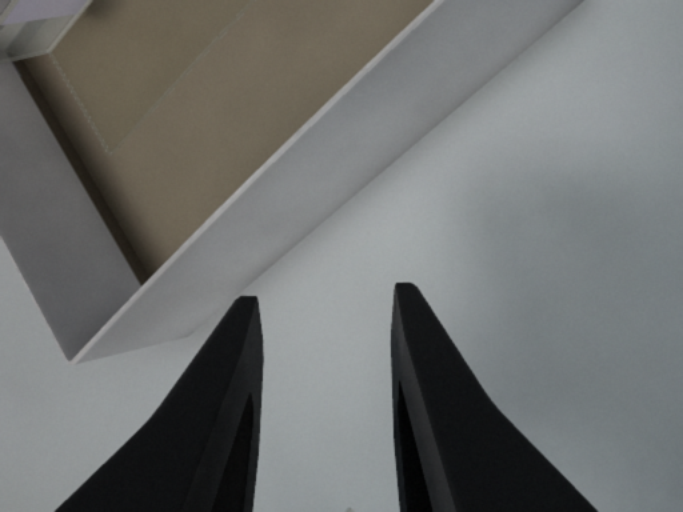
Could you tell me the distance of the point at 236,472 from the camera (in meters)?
0.098

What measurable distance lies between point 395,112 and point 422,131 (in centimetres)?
2.3

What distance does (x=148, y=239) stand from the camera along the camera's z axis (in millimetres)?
255

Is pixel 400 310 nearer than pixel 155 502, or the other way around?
pixel 155 502

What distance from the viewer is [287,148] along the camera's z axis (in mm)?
167

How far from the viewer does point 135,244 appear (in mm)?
258

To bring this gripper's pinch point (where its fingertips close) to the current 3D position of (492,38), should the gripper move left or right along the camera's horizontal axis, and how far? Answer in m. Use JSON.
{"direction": "right", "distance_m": 0.042}

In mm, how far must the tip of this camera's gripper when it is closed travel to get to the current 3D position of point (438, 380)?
36

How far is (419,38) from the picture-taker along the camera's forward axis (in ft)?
0.510

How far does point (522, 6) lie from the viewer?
168 millimetres

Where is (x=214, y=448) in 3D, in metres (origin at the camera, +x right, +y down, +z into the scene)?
(-0.014, 0.022, 0.075)

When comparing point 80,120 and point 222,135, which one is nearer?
point 222,135

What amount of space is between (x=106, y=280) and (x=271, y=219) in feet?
0.250

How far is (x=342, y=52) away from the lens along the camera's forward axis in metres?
0.216

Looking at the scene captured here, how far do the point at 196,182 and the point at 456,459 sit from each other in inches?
7.71

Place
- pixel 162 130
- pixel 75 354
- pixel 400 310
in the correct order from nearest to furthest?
pixel 400 310
pixel 75 354
pixel 162 130

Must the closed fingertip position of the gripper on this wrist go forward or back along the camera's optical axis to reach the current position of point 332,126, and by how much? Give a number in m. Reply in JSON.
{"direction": "forward", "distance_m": 0.059}

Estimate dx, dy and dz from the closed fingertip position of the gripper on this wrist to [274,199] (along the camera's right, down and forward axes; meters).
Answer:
(-0.016, -0.025, 0.076)

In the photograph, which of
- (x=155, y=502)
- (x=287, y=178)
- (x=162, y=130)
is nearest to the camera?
(x=155, y=502)

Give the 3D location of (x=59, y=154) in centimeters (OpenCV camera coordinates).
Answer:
(-10.9, -3.9, 26.0)

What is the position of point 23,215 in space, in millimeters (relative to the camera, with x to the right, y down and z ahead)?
(-107, -14, 226)

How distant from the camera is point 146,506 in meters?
0.063

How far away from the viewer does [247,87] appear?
0.763 feet

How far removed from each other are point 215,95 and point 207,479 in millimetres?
187

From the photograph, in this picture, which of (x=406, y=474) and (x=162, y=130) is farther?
(x=162, y=130)

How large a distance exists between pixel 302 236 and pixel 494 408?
0.156 meters
